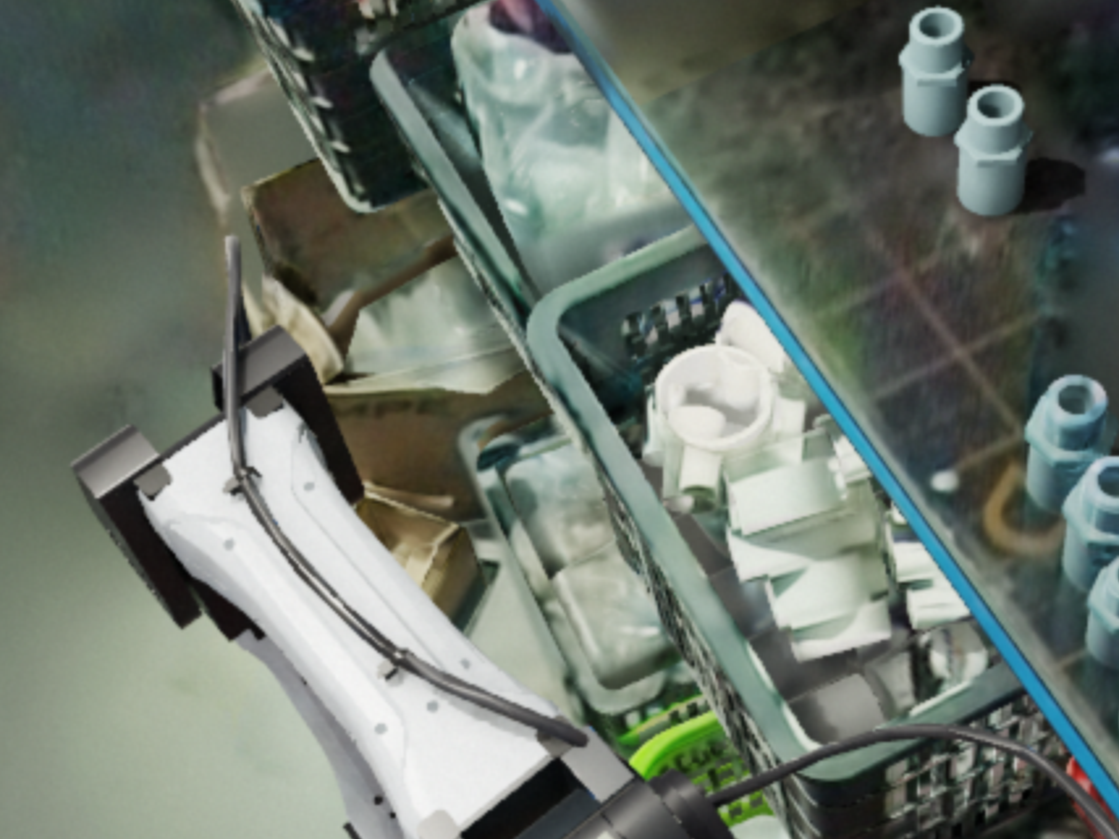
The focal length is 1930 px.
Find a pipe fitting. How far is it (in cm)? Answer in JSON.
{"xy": [944, 53], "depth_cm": 91.4}
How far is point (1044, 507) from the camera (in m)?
0.832
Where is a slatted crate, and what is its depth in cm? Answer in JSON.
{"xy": [601, 360], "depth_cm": 119.3}
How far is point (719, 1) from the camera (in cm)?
102.9
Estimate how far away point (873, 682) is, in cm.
116.8
